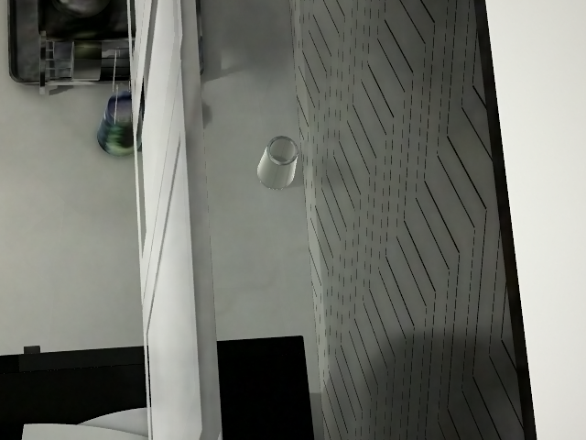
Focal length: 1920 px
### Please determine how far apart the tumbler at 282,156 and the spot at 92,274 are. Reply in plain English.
The 3D distance between the tumbler at 282,156 and the spot at 92,274 comes to 40 cm.

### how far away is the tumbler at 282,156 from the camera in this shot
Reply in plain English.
The distance between the camera and the tumbler at 282,156 comes out to 339 cm.

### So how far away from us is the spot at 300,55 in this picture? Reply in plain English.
From the lens, the spot at 300,55 is about 349 cm away.

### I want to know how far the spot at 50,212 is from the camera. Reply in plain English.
The spot at 50,212 appears at a camera distance of 341 cm.

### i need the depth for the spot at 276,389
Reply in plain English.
The spot at 276,389 lies at roughly 301 cm from the camera.

